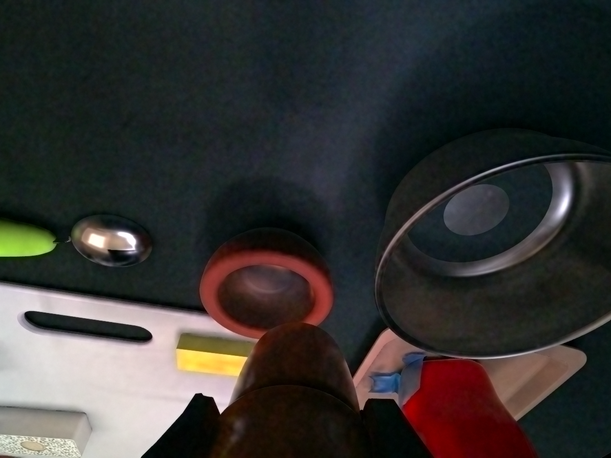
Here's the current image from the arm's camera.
The camera sees the spot at pixel [555, 434] at a depth of 36 cm.
Comparing the metal bowl at [570, 263] with the yellow block at [223, 359], the nearer to the camera is the metal bowl.
Checking the reddish-brown dish at [265, 296] against the white block at [47, 439], the farther from the camera turns out to be the white block.
Between the spot at pixel [47, 93] and the spot at pixel [71, 365], the one more in the foreground is the spot at pixel [47, 93].
